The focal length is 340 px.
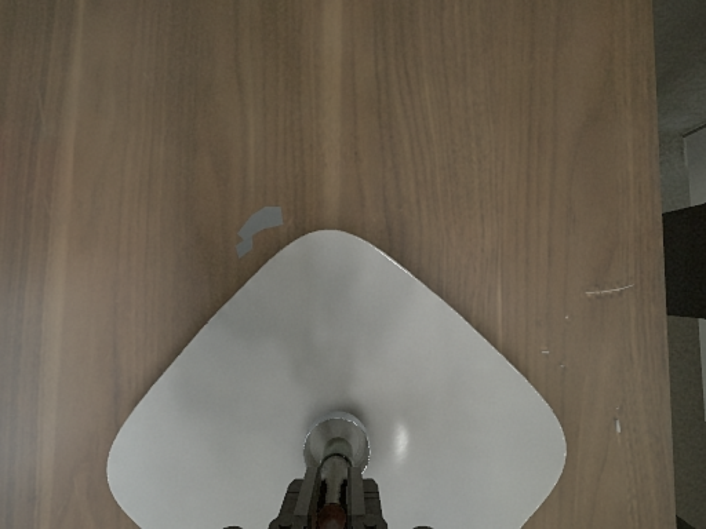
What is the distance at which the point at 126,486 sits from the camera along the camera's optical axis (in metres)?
0.190

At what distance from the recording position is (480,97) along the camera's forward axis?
0.231m

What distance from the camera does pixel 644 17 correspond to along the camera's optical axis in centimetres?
23.5

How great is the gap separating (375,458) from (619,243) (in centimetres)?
20.9

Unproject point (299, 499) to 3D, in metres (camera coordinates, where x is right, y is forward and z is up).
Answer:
(-0.021, 0.135, -0.093)

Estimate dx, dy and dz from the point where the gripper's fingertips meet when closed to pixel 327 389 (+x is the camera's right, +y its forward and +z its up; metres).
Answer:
(-0.007, 0.057, 0.028)

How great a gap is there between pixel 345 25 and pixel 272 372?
0.769 ft

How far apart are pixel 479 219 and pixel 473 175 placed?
0.097 feet

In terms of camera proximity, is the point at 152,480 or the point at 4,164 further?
the point at 4,164

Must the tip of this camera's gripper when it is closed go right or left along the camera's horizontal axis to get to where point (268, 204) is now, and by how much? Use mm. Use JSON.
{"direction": "left", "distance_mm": 47}

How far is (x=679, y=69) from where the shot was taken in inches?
32.43

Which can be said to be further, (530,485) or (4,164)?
(4,164)

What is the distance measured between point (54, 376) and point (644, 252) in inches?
15.27

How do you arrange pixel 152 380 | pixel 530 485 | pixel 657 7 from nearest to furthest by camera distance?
pixel 530 485 < pixel 152 380 < pixel 657 7

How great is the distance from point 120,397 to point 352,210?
7.43 inches

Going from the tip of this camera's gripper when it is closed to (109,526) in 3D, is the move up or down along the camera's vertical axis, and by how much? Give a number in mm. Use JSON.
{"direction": "down", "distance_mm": 57}

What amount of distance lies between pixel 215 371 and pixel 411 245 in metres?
0.144

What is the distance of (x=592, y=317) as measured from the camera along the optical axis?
0.728ft

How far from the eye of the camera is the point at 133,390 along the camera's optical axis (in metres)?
0.216

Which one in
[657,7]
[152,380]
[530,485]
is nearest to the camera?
[530,485]

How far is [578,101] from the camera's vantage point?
23.1cm

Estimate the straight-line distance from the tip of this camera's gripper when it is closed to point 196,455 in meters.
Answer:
0.097

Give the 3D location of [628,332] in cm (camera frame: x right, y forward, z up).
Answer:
(17.8, 22.2, -4.4)

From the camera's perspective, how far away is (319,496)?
149 millimetres

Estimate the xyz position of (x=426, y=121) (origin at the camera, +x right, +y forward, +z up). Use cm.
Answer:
(4.9, 22.9, 9.5)

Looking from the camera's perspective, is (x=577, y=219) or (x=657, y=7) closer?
(x=577, y=219)

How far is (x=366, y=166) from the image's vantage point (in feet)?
0.744
